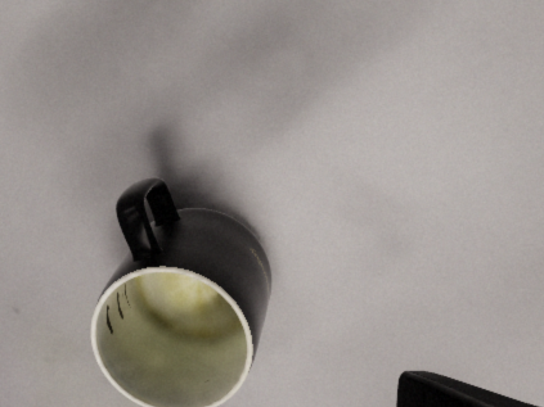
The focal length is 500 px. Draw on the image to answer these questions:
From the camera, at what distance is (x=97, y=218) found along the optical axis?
12.56 inches

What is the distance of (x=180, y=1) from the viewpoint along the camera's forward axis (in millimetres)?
284

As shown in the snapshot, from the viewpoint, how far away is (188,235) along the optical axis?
261mm

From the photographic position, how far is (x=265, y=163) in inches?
12.07

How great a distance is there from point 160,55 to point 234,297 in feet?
0.50

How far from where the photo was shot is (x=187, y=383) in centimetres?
27.5

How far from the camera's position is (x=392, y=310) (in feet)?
1.08

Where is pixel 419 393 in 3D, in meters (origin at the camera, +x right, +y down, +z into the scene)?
(0.030, 0.039, 0.107)

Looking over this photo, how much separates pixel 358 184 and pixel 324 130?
38mm

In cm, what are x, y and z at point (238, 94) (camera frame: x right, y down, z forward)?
(-2.1, -6.5, 29.6)

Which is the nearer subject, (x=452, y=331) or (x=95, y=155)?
(x=95, y=155)

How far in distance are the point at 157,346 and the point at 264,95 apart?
167 mm

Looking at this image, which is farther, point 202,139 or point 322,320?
point 322,320

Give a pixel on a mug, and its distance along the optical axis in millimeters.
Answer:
[148,344], 297 millimeters

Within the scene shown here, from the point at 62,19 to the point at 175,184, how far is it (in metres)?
0.12

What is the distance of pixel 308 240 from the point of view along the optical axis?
318 millimetres

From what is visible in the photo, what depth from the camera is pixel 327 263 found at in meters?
0.32

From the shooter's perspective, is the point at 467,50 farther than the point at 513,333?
No
